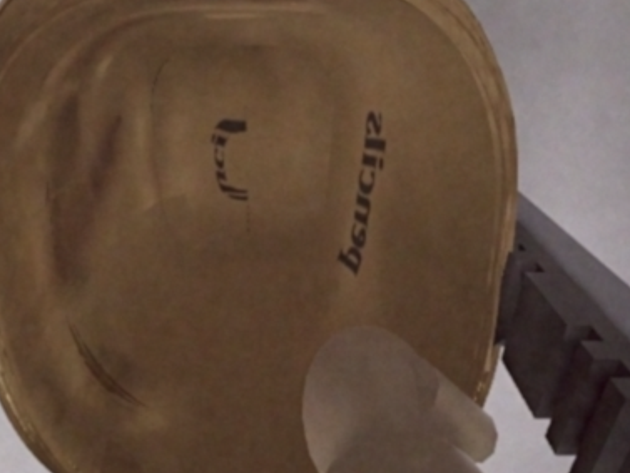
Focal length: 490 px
Can you tell how far the brown bag-shaped holder at (306, 99) is from the camera in m? Format: JSON
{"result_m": 0.117}
Taking depth into account, what's the distance between the spot at pixel (129, 249) and the brown bag-shaped holder at (306, 99) in m? Format: JSON
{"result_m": 0.054}
From where the camera stands, is the spot at pixel (241, 122) or the spot at pixel (131, 385) closer? Format: JSON
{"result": "spot at pixel (131, 385)"}
please estimate depth for the spot at pixel (134, 355)
Give it in m. Format: JSON
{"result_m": 0.092}
